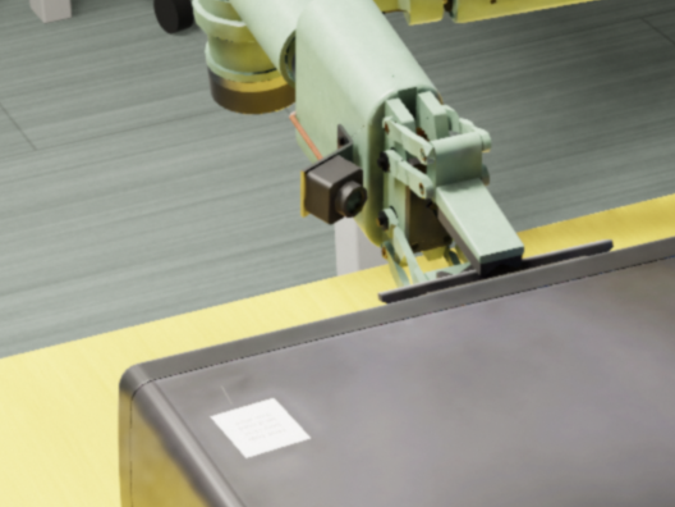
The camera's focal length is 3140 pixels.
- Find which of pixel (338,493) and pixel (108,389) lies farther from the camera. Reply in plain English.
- Pixel (108,389) is deeper.
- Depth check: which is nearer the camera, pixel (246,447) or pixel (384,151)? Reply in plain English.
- It looks like pixel (246,447) is nearer.
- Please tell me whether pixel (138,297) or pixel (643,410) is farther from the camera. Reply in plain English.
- Probably pixel (138,297).
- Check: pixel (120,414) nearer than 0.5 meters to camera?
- Nope
